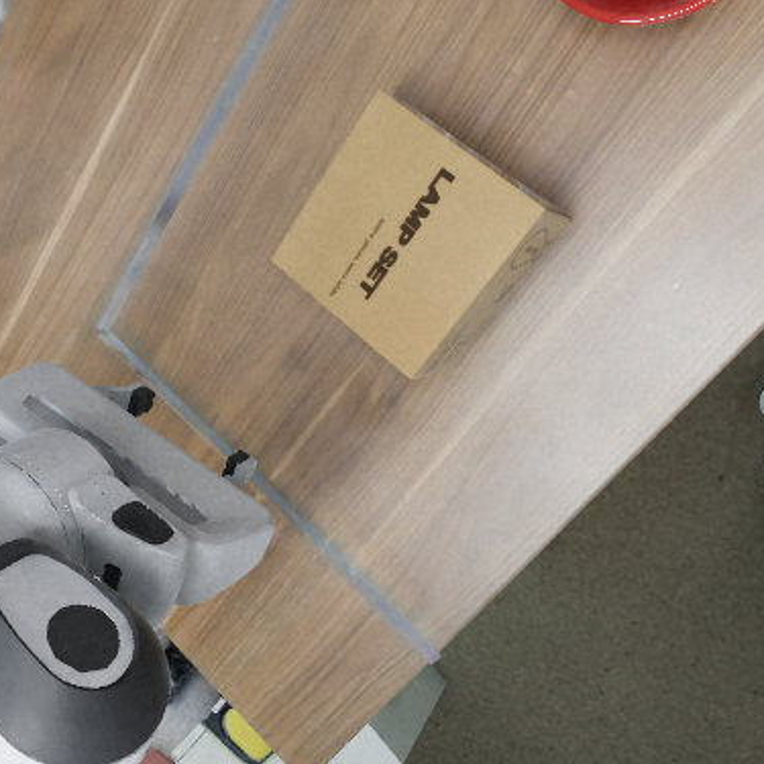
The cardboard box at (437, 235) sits 58.1 cm from the camera.
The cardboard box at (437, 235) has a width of 16.8 cm.
